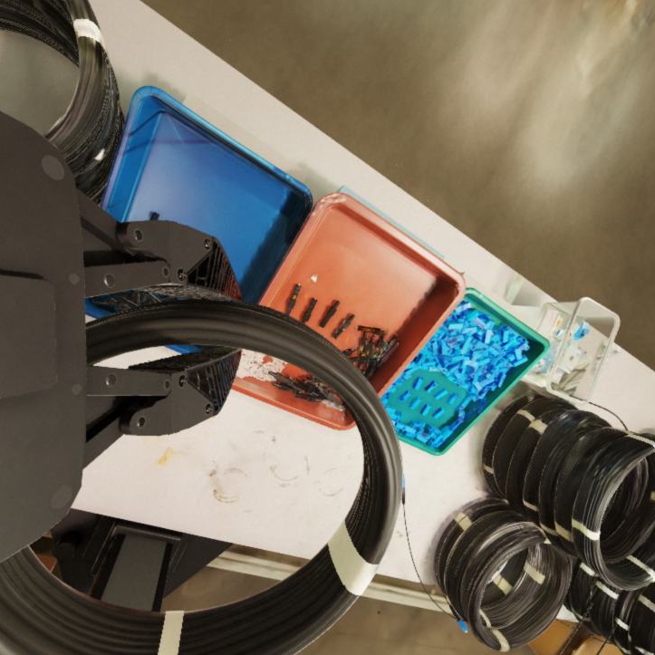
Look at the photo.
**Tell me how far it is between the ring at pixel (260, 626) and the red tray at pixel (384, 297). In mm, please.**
441

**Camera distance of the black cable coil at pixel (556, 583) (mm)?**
730

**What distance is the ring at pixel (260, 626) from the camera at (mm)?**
220

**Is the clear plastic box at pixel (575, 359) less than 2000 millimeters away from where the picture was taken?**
yes

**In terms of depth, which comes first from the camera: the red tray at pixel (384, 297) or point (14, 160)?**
point (14, 160)

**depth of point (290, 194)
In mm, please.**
465

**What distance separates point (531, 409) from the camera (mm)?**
717

